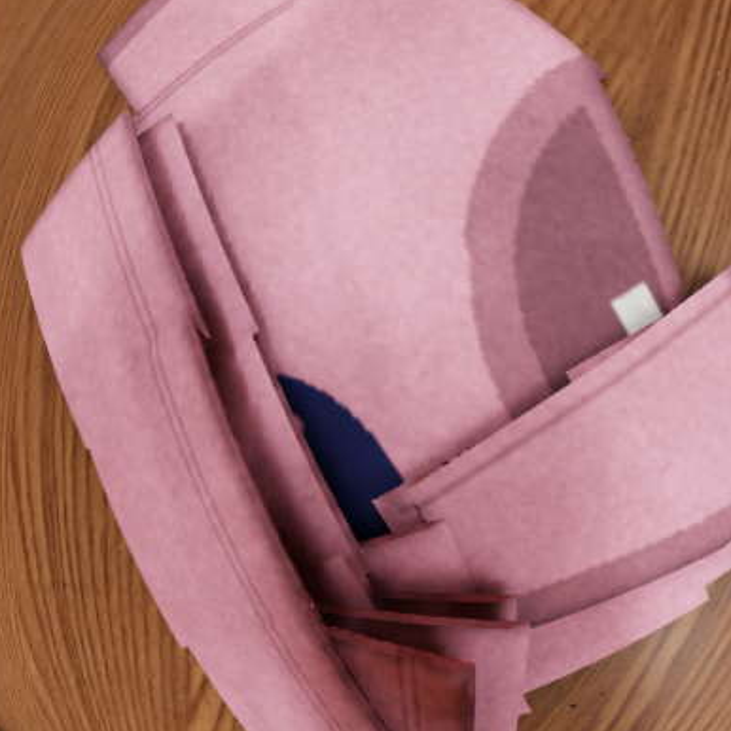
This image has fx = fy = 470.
Question: At what distance from the camera does the spot at pixel (254,489) appear? (in inches)
Answer: 4.3 inches

Question: What distance separates the spot at pixel (570,105) from the camera? (in inches)
Answer: 4.5 inches

Question: If I drew a straight line from the spot at pixel (184,493) to the spot at pixel (722,260), how long would it be? (in inches)
Answer: 6.8 inches

Question: Find the distance between the spot at pixel (254,489) and the spot at pixel (258,720). (in inches)
Answer: 3.6 inches

Question: Camera distance of the spot at pixel (258,720)? (in inches)
Answer: 4.9 inches

Question: How far away from the viewer does the spot at pixel (184,493) sit? (in inches)
Answer: 4.7 inches

Question: How far from the spot at pixel (669,19) is the spot at pixel (570,105)? (in inches)
Answer: 2.5 inches

